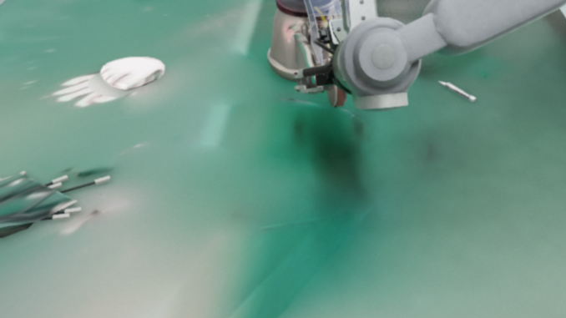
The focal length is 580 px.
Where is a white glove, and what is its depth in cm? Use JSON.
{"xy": [146, 67], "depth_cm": 110.6}
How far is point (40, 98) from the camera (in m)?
1.064
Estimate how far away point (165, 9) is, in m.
1.356
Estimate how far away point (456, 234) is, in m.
0.796
